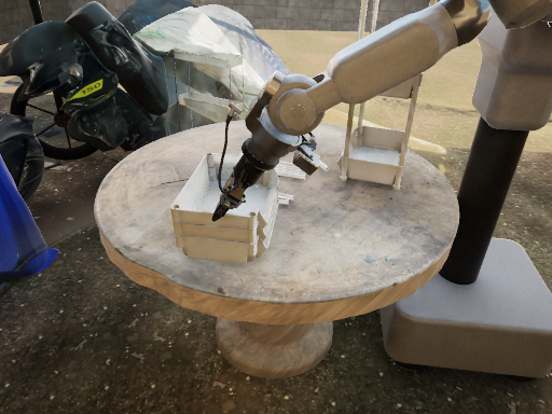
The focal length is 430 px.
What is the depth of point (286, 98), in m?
0.637
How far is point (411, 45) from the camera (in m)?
0.596
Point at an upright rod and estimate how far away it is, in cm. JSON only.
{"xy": [352, 114], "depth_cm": 114.4}
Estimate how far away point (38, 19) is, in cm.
211.8
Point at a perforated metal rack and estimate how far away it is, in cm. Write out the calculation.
Location: (212, 60)
Endpoints: (208, 55), (208, 109)
Span in the image = 109 - 55 = 54 px
True span: about 27.1 cm
Distance = focal length * true span / span in the image = 430 * 27.1 / 54 = 215.8 cm
